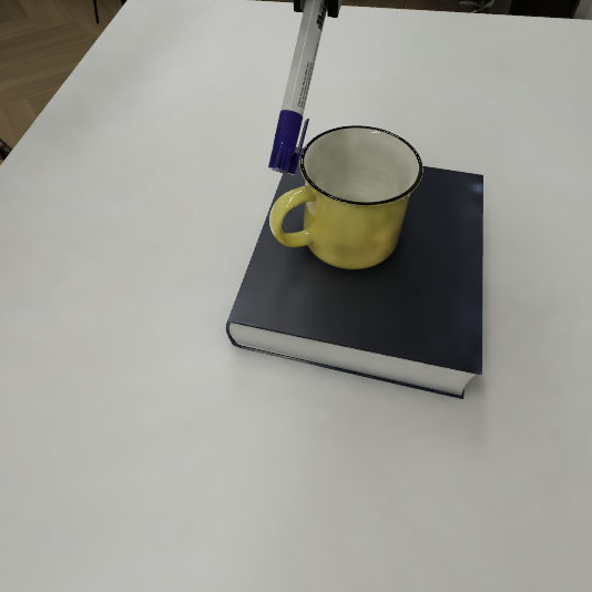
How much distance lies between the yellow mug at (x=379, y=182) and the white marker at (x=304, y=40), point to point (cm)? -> 16
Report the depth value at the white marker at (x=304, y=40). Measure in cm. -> 29
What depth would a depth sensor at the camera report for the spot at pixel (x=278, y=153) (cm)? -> 30
